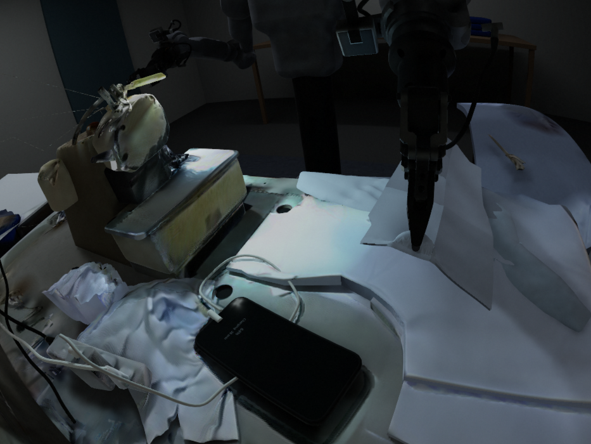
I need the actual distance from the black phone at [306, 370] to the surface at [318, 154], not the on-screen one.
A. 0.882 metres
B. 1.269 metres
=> A
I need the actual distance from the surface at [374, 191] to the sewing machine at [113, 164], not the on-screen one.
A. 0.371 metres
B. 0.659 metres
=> A
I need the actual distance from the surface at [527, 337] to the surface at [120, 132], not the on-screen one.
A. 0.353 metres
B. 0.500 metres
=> B
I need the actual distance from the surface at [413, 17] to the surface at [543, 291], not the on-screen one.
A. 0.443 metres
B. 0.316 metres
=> B
